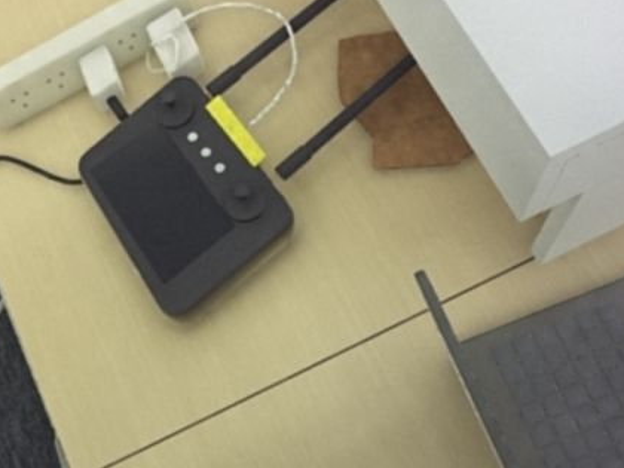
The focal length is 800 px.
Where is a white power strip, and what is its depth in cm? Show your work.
Location: (103, 48)
Edges: (74, 26), (105, 111)
Span in pixels = sqrt((105 - 74)**2 + (111 - 26)**2) = 90 px
Actual span ~ 8.0 cm
Distance from the camera = focal length * actual span / span in pixels = 800 * 8.0 / 90 = 71.1 cm
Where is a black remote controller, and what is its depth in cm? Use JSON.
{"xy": [187, 153], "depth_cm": 69.7}
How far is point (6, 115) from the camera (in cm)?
75.0
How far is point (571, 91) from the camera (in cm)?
46.5
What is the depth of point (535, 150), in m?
0.468
